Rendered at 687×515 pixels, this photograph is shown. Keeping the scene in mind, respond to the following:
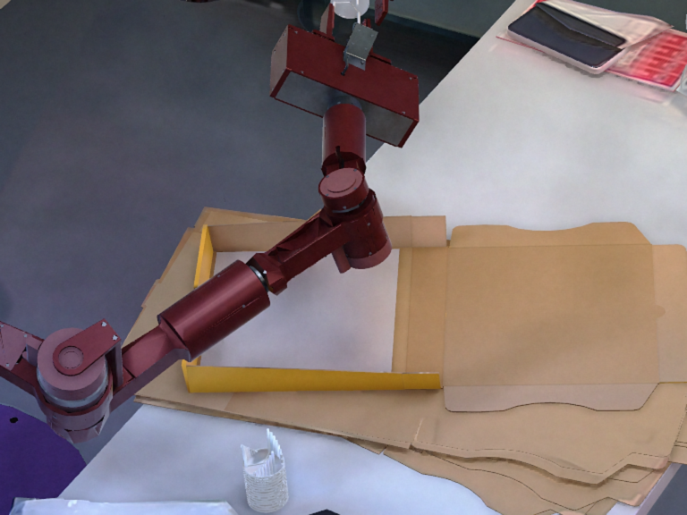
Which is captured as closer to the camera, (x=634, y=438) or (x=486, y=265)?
(x=634, y=438)

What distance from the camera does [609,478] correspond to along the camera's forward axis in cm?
273.5

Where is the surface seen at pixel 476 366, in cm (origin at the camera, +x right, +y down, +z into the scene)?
(14.8, 12.1, 286.9)

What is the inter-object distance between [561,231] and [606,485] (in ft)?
1.348

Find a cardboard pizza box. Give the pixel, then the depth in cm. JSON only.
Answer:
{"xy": [566, 345], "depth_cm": 288.4}

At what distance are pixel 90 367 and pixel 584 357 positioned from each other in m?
0.631

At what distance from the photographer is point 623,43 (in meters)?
3.295

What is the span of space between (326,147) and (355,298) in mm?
282

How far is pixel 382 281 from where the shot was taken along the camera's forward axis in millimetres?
2987

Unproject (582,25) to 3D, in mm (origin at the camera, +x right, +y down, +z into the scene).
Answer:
(308, -299, 3322)

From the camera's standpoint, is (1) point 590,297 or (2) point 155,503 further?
(1) point 590,297

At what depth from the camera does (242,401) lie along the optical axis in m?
2.858

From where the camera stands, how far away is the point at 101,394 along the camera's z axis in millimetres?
2539

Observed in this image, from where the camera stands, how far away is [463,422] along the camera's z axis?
9.206ft

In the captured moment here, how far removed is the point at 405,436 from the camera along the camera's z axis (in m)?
2.796

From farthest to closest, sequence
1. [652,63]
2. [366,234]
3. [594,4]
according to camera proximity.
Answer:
[594,4]
[652,63]
[366,234]

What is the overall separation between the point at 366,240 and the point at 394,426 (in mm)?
222

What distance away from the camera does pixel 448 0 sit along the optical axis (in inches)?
178.22

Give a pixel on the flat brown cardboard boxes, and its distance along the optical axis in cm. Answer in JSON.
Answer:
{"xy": [578, 432], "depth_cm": 278.1}
